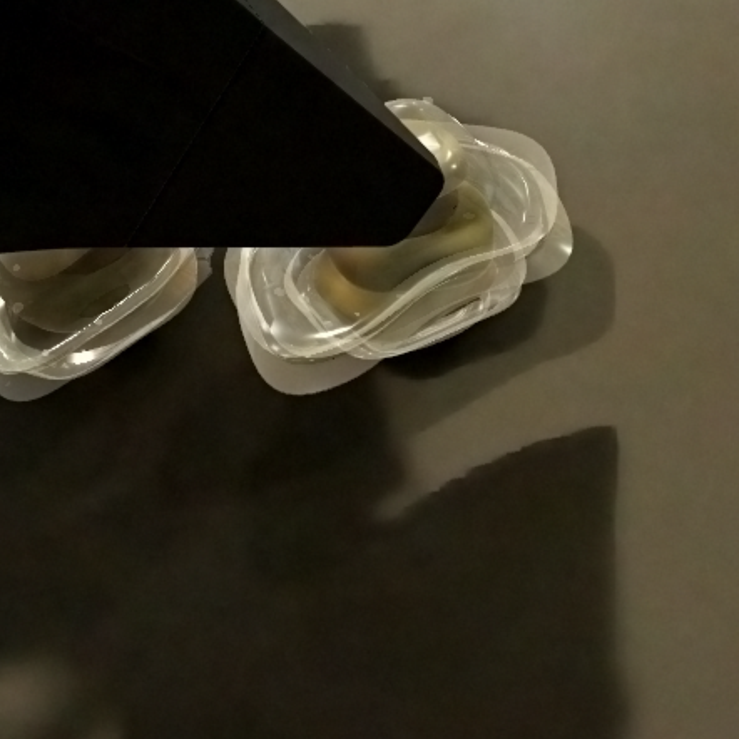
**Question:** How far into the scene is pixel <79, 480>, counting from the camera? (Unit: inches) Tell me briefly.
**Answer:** 8.2 inches from the camera.

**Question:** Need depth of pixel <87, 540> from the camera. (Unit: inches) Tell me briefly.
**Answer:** It's roughly 7.8 inches from the lens.

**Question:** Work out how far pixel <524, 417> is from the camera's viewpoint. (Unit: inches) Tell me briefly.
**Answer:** The camera is 7.7 inches from pixel <524, 417>.

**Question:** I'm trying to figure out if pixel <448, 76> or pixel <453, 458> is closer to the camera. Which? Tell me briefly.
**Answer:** Pixel <453, 458>.

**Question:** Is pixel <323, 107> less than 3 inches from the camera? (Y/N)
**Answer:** N.

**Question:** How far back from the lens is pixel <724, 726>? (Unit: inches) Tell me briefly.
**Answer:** The camera is 6.2 inches from pixel <724, 726>.

